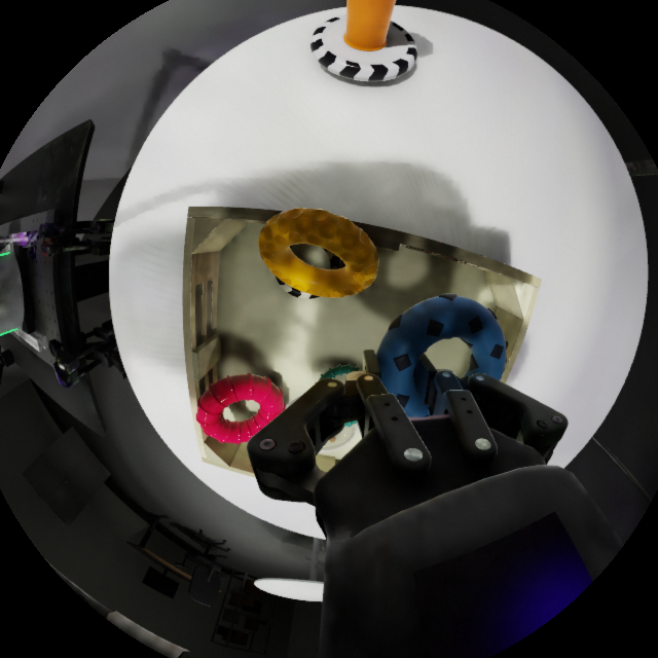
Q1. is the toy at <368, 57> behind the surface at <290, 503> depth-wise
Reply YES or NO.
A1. NO

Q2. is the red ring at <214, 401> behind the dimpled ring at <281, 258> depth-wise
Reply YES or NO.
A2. YES

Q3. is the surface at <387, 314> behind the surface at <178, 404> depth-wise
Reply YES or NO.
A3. NO

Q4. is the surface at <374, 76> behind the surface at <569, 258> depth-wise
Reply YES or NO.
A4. NO

